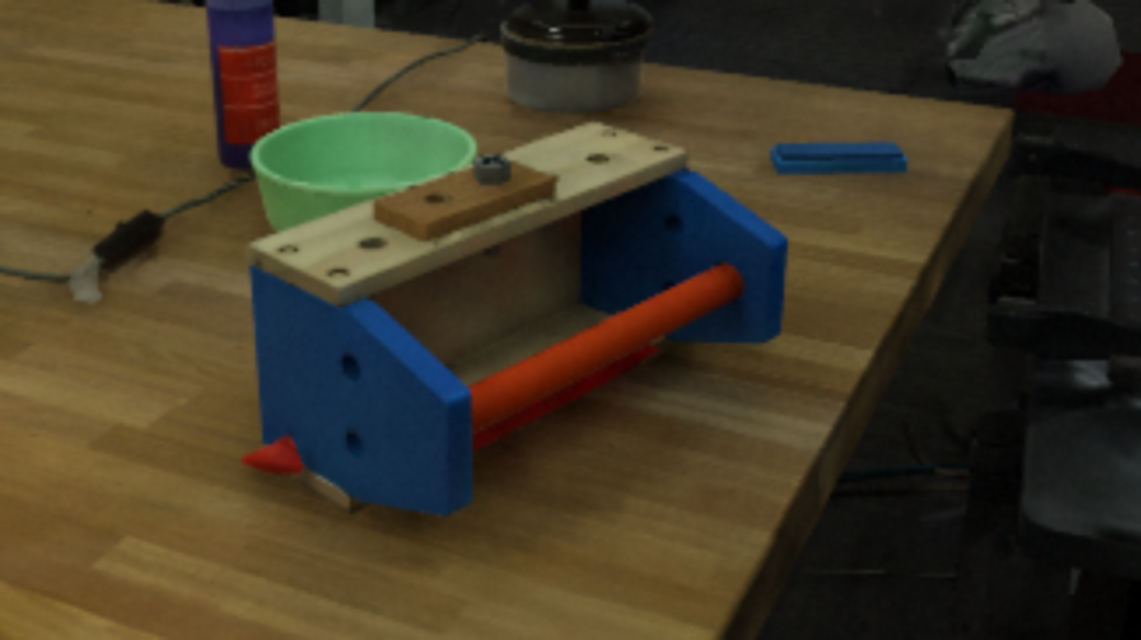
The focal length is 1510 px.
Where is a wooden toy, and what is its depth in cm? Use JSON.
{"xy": [376, 316], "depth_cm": 67.8}
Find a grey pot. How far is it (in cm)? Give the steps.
Pixel: (533, 78)
Edge pixels: (504, 64), (639, 81)
Size in pixels = sqrt((639 - 504)^2 + (81 - 64)^2) = 136 px
Physical size ≈ 11.4 cm
Depth = focal length * physical size / size in pixels = 1510 * 11.4 / 136 = 126.6 cm
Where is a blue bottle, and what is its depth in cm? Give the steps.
Pixel: (239, 75)
Edge pixels: (210, 76), (276, 72)
Size in pixels = sqrt((276 - 210)^2 + (76 - 72)^2) = 66 px
Physical size ≈ 5.0 cm
Depth = focal length * physical size / size in pixels = 1510 * 5.0 / 66 = 114.4 cm
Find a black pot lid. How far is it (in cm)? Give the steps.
Pixel: (540, 19)
Edge pixels: (511, 15), (650, 15)
Size in pixels = 650 - 511 = 139 px
Physical size ≈ 11.6 cm
Depth = focal length * physical size / size in pixels = 1510 * 11.6 / 139 = 126.0 cm
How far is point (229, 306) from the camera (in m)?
0.938
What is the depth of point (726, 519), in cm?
71.4
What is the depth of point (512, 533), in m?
0.707
